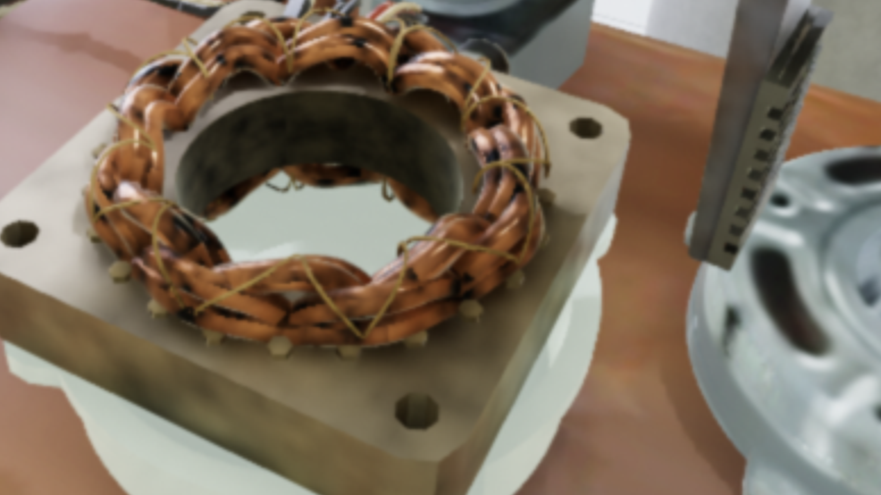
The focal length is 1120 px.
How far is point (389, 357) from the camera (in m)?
0.179
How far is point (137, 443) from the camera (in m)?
0.189
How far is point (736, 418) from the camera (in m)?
0.231
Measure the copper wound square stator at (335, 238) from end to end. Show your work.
Actual size ≈ 9.8 cm
Edges: (93, 119), (546, 342)
Size in pixels = √((546 - 93)² + (342 - 119)²) = 505 px
